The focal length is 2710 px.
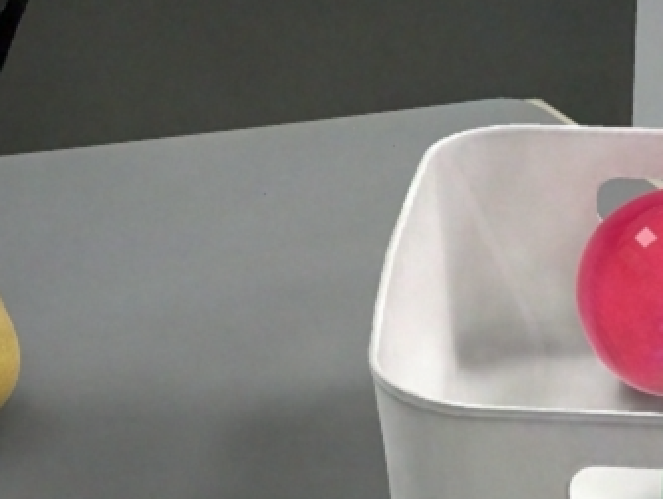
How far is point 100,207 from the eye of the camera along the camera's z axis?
1.280m

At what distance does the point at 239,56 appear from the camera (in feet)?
5.077

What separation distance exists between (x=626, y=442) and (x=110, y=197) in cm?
50.6

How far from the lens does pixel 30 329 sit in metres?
1.142

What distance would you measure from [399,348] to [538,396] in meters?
0.141

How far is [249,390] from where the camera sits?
3.553 ft

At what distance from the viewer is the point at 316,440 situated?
1.039 m

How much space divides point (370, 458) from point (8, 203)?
32.5 centimetres

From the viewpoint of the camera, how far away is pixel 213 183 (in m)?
1.311

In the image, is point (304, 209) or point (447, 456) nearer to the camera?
point (447, 456)

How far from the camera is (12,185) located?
51.49 inches

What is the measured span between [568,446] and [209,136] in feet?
1.871

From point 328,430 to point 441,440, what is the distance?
0.206m

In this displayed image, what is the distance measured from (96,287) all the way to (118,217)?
87 mm

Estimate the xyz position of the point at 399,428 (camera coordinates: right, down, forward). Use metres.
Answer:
(0.022, 0.057, 0.857)

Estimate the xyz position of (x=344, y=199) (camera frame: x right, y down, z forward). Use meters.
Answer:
(0.006, -0.024, 1.291)

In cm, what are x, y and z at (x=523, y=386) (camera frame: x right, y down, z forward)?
(7.6, 5.5, 107.8)

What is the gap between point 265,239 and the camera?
1.241m

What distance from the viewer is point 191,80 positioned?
5.064 feet
